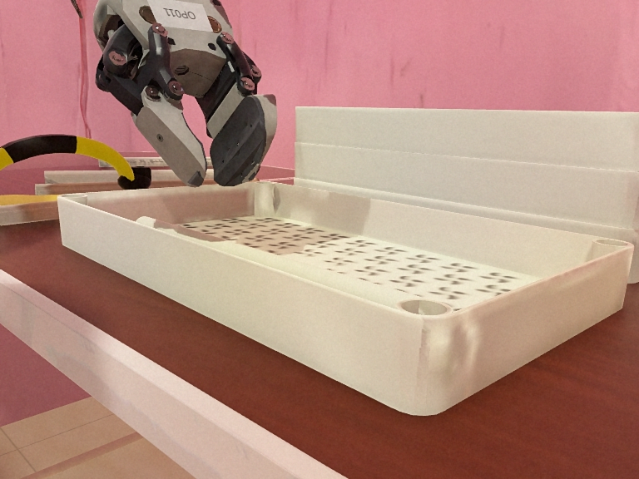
(1) How much farther away does point 228,143 sit than point 143,96?
Solution: 1.7 inches
(2) What's the as-the-crow-flies distance from the white tray at 534,141 to point 143,96?
Solution: 9.4 inches
(3) In terms of depth, which comes first from the camera: the white tray at 534,141 or point 141,239?
Solution: point 141,239
(4) Distance from camera to point 81,145: does it exceed 14 inches? Write 1 for yes and 0 for no.
Solution: 1
(5) Work out how far point 81,145 is from point 175,195.
Solution: 5.3 inches
(6) Distance from point 141,239 to point 582,130?
Solution: 10.4 inches
(7) What distance is point 326,367 from the camera at?
Solution: 8.0 inches
(8) Nearer to camera: point 175,195, or point 582,130?
Solution: point 582,130
